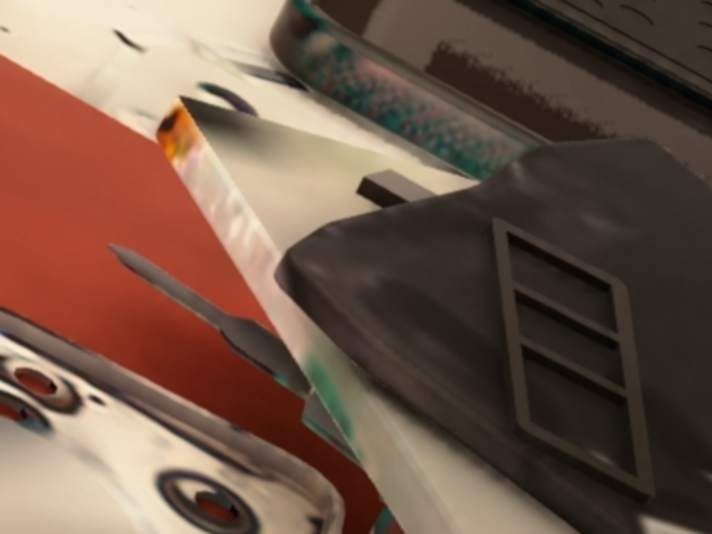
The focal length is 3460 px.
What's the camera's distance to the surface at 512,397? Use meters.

0.282

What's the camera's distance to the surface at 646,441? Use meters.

0.288

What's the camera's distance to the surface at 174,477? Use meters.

0.300

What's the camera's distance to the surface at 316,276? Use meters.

0.285

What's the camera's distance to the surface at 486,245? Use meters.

0.308

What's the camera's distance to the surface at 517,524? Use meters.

0.273

